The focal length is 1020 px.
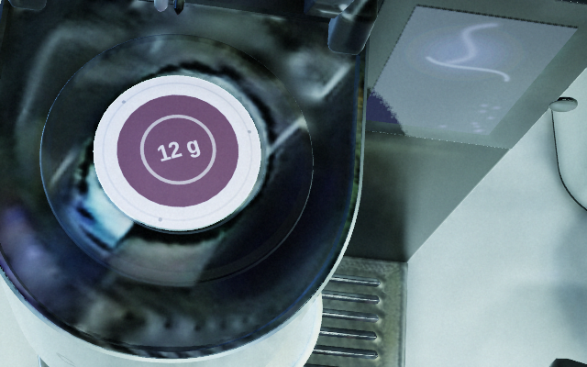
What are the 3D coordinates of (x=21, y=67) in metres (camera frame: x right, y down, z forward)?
(-0.086, -0.037, 0.322)

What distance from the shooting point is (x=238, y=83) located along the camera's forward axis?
329 millimetres

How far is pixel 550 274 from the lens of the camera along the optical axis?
642 millimetres

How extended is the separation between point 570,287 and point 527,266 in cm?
3.0

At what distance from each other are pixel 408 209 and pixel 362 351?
3.92 inches

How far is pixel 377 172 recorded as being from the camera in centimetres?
46.2

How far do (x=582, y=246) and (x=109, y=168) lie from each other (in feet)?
1.391

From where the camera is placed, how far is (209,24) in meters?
0.338

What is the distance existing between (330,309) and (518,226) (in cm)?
15.4

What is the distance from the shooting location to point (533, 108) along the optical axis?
1.282 feet

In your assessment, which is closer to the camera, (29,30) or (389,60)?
(29,30)

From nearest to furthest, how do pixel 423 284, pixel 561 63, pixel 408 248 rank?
pixel 561 63, pixel 408 248, pixel 423 284

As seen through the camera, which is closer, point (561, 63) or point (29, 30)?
point (29, 30)

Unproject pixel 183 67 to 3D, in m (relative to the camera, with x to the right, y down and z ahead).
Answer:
(-0.035, -0.037, 0.328)

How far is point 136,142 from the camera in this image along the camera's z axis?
1.014 feet

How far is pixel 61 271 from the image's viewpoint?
0.990 feet

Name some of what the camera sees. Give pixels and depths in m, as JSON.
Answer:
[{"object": "coffee pod", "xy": [188, 167], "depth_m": 0.308}]

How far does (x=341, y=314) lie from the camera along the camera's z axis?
1.860 feet
